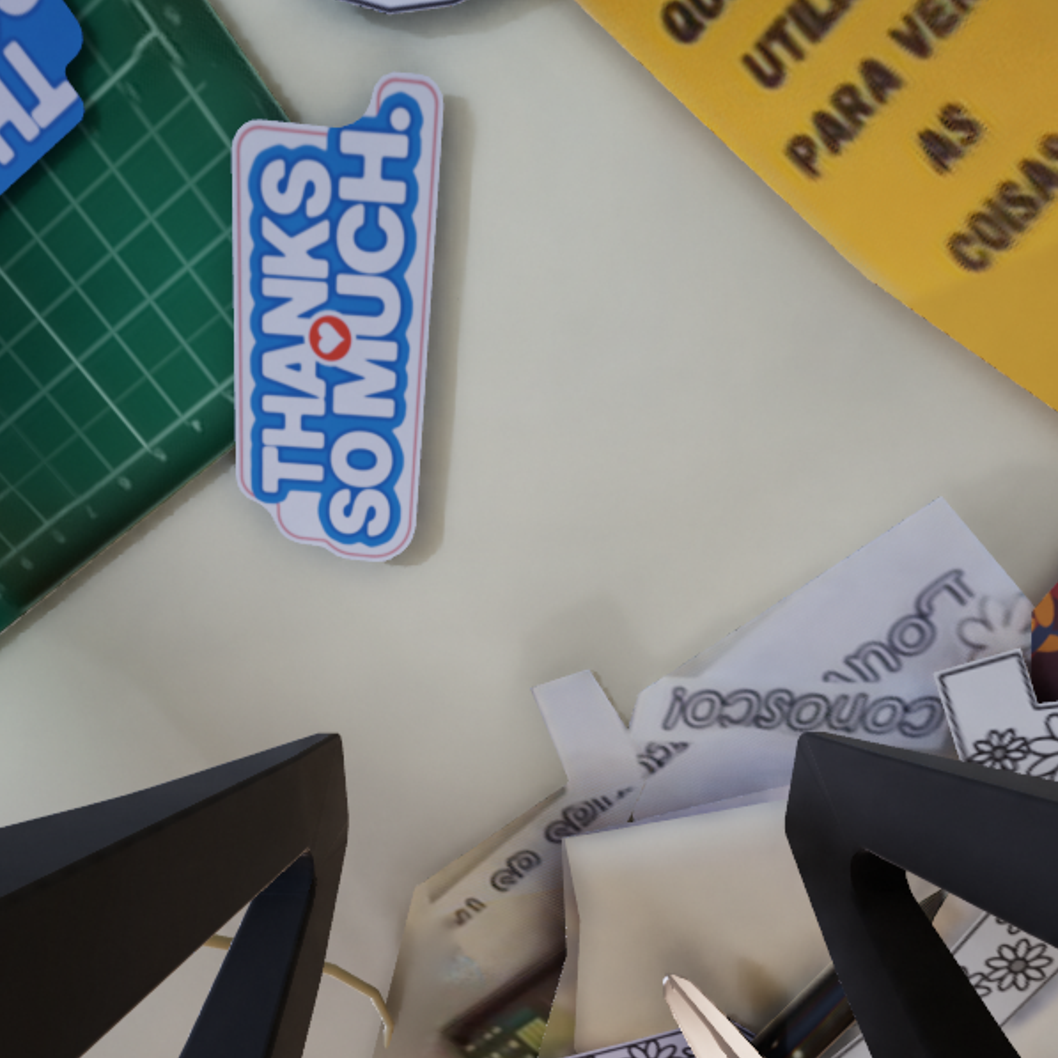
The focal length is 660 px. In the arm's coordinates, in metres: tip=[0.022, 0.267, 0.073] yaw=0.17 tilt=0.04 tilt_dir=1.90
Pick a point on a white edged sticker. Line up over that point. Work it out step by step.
White edged sticker: at (303, 399)
Where the gripper would land: (538, 611)
Gap right in the picture ≈ -0.048 m
Gap up in the picture ≈ 0.046 m
Picture right, in the arm's axes = (cos(yaw), sin(yaw)) = (cos(0.17), sin(0.17)) = (0.986, 0.169)
Picture up, in the arm's axes = (-sin(yaw), cos(yaw)) = (-0.169, 0.986)
Move = gap right × picture right + gap up × picture up = -0.048 × (0.986, 0.169) + 0.046 × (-0.169, 0.986) = (-0.055, 0.037) m
Goal = tip + move = (0.022, 0.267) + (-0.055, 0.037) = (-0.033, 0.304) m
Distance to move = √((-0.055)² + 0.037²) = 0.066 m
Lined up already (within 0.02 m)? 0.066 ≥ 0.02, so no
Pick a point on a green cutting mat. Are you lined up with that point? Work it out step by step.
Green cutting mat: at (66, 371)
Where the gripper would land: (538, 611)
Gap right in the picture ≈ -0.096 m
Gap up in the picture ≈ 0.051 m
Picture right, in the arm's axes = (cos(yaw), sin(yaw)) = (cos(0.17), sin(0.17)) = (0.986, 0.169)
Picture up, in the arm's axes = (-sin(yaw), cos(yaw)) = (-0.169, 0.986)
Move = gap right × picture right + gap up × picture up = -0.096 × (0.986, 0.169) + 0.051 × (-0.169, 0.986) = (-0.103, 0.034) m
Goal = tip + move = (0.022, 0.267) + (-0.103, 0.034) = (-0.081, 0.301) m
Distance to move = √((-0.103)² + 0.034²) = 0.108 m
Lined up (within 0.02 m)? 0.108 ≥ 0.02, so no
